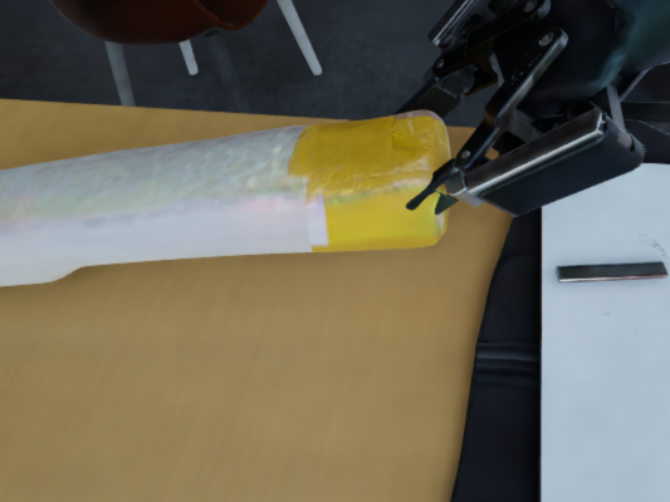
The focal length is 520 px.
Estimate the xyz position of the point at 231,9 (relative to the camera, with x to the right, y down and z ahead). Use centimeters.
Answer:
(-22.7, -53.2, 113.7)

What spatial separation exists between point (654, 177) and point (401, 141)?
186 millimetres

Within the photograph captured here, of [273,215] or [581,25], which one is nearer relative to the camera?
[581,25]

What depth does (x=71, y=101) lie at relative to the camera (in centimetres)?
177.9

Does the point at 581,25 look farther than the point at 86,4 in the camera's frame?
No

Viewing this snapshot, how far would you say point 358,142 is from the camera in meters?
0.282

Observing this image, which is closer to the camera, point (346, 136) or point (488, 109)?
point (488, 109)

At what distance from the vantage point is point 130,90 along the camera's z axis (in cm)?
139.8

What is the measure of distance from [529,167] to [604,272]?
0.136 m

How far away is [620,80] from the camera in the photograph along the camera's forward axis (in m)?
0.212

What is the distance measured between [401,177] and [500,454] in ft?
0.504

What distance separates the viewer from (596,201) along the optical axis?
0.344 m

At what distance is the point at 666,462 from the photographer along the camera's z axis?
0.256 m

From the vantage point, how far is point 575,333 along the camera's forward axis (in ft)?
0.974

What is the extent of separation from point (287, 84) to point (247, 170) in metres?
1.482

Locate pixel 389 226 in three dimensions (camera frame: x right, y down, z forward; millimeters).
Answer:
(29, -13, 285)

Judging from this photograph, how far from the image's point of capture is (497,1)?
287mm
